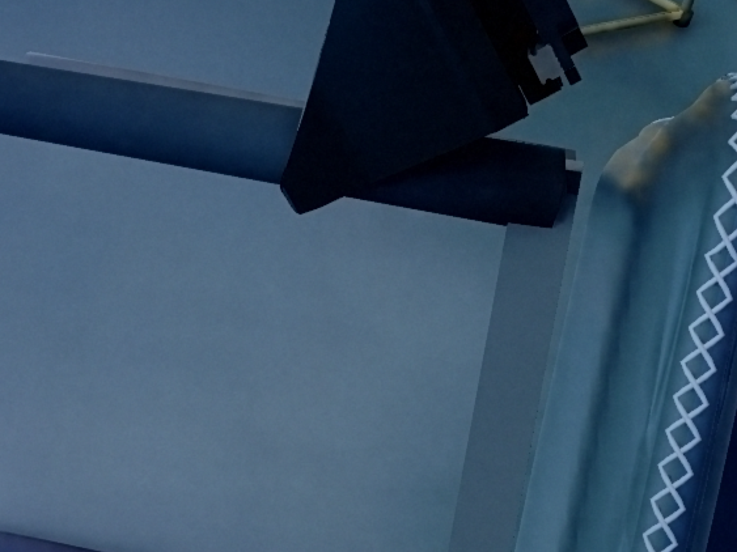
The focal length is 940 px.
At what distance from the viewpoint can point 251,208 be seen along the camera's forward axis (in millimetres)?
928

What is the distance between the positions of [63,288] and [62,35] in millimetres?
353

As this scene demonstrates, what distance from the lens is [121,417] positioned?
0.781m

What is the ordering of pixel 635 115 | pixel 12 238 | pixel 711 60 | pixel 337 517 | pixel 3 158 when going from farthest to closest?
pixel 711 60 → pixel 635 115 → pixel 3 158 → pixel 12 238 → pixel 337 517

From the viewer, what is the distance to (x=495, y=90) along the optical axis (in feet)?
0.836

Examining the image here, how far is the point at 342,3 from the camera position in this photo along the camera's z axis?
0.260m

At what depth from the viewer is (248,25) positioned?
3.597 feet

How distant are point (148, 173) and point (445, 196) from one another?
703 millimetres

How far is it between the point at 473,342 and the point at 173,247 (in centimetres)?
29.5

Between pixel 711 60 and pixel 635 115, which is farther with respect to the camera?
pixel 711 60

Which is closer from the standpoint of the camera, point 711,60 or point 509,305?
point 509,305

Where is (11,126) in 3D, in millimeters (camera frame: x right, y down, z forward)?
(-114, -48, 304)

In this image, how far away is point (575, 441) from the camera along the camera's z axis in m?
0.366

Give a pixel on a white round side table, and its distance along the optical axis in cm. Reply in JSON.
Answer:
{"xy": [683, 16], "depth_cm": 114.8}

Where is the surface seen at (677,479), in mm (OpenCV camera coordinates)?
(93, 61, 278)

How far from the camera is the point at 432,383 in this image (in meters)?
0.823

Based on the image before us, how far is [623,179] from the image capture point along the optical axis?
41.9cm

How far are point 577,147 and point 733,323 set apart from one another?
76.7 cm
